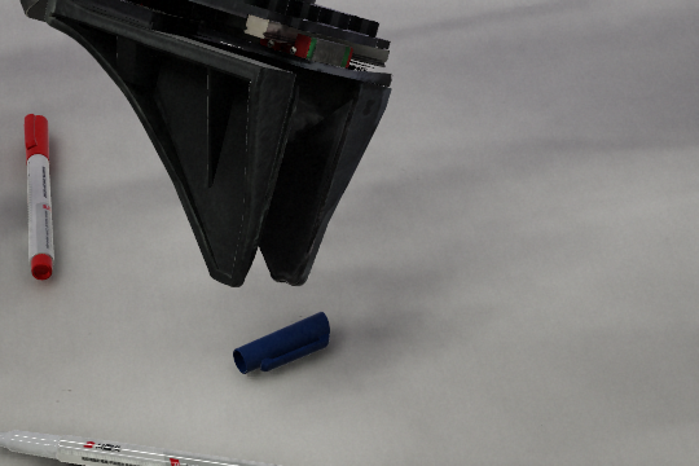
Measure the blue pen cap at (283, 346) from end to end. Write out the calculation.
Physical size ~ 4.1 cm
Edges: (236, 367), (330, 326)
Size in pixels = sqrt((330 - 236)**2 + (367 - 326)**2) = 103 px
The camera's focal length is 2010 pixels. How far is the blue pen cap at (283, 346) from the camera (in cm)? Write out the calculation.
Depth = focal length * physical size / size in pixels = 2010 * 4.1 / 103 = 80.0 cm
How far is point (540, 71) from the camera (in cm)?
100.8
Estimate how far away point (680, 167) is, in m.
0.91
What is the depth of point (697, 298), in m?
0.82
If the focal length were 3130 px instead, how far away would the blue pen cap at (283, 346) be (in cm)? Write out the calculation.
Depth = focal length * physical size / size in pixels = 3130 * 4.1 / 103 = 124.6 cm
